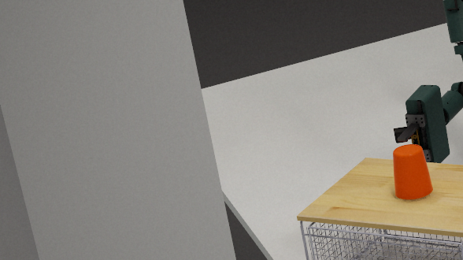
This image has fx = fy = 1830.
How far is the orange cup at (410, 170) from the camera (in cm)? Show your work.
Physical span ≈ 10.2 cm
Edges: (407, 144), (415, 199)
Span in pixels = √((415 − 407)² + (199 − 144)²) = 56 px
Depth = focal length × physical span ÷ span in pixels = 1830 × 10.2 ÷ 56 = 333.3 cm
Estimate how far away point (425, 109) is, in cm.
358.7
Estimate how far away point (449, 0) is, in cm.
372.9
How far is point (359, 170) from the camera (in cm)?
349.0
